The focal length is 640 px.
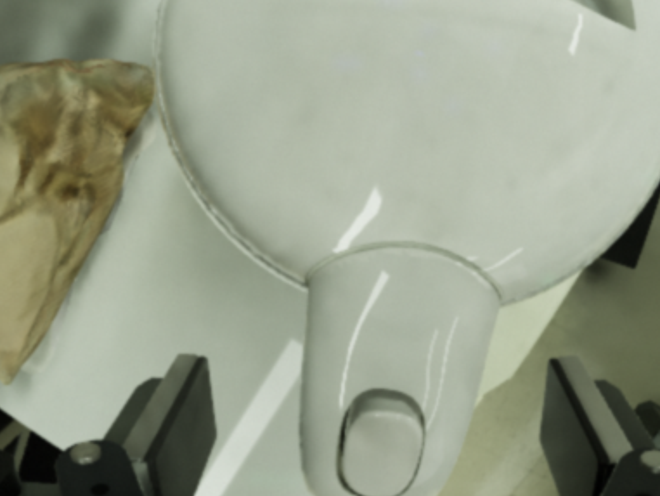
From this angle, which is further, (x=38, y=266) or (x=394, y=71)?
(x=38, y=266)

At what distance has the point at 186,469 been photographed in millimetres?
114

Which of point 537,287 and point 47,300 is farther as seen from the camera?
point 47,300

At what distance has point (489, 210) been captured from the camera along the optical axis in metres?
0.106

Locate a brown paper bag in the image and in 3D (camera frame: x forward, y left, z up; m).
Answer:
(9, 156), at (0.270, 0.150, 0.041)

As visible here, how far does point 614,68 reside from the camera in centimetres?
10.0

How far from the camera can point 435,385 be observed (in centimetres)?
12.0

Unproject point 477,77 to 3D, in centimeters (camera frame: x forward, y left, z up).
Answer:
(9.7, -2.3, 2.7)

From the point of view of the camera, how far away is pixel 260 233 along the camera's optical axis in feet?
0.381

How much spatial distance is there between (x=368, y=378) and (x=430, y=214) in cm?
3.6

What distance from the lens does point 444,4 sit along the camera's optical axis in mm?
93

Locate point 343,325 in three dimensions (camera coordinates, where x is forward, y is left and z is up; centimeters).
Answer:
(11.8, -0.3, -1.4)

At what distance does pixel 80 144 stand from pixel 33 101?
31mm

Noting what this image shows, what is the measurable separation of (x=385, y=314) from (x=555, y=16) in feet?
0.197

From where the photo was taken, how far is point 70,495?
0.082 meters

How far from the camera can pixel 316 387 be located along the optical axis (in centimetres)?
12.6

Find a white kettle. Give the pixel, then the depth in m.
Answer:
(366, 44), 0.097 m

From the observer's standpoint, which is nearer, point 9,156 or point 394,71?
point 394,71
